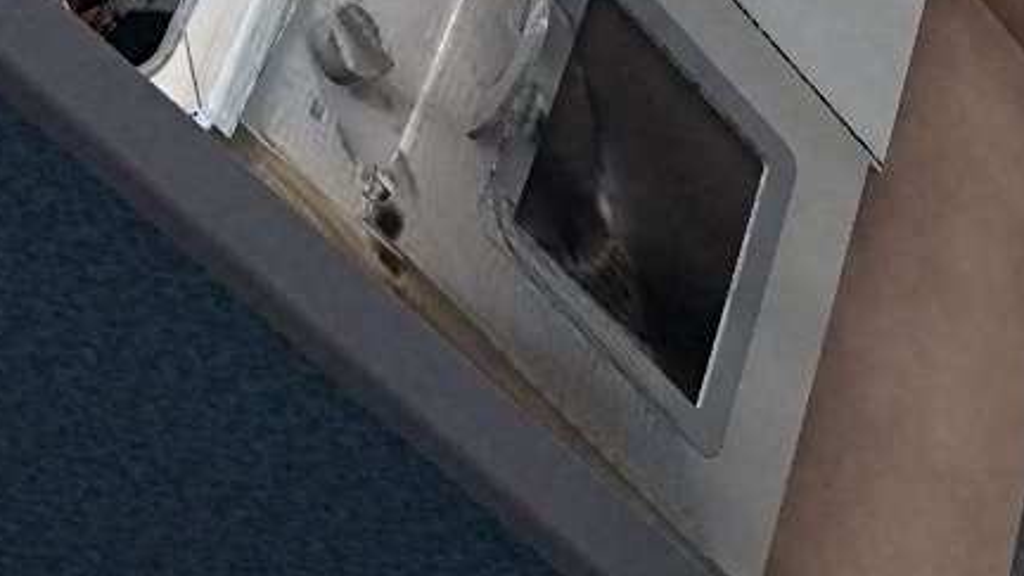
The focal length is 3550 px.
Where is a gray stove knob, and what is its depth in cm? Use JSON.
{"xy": [352, 41], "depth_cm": 170.3}
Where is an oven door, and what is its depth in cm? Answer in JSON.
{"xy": [655, 278], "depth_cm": 185.8}
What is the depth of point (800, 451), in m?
2.00
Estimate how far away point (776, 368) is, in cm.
191.1
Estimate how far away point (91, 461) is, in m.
1.52
